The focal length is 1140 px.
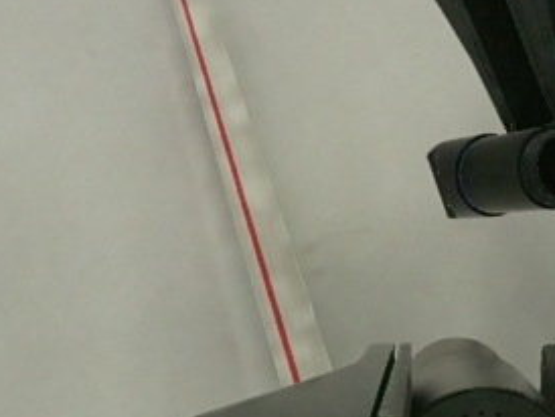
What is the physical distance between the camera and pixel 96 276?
1.765 feet

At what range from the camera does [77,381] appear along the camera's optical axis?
0.49 m

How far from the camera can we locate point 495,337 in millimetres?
442

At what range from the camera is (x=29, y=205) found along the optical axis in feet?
1.94

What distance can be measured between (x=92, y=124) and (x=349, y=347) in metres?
0.23

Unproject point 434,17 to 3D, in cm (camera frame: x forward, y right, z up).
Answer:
(59.7, 8.3, 10.0)

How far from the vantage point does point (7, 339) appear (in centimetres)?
52.7

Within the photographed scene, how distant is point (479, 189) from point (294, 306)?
0.421 feet

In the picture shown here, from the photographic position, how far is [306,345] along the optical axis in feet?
1.43

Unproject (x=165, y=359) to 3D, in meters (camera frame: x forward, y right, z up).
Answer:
(0.488, -0.047, -0.064)

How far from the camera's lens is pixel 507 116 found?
35.7 centimetres

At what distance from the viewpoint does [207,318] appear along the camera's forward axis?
0.50m

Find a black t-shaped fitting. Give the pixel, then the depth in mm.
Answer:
(503, 189), 330 mm

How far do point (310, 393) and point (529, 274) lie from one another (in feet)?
1.08
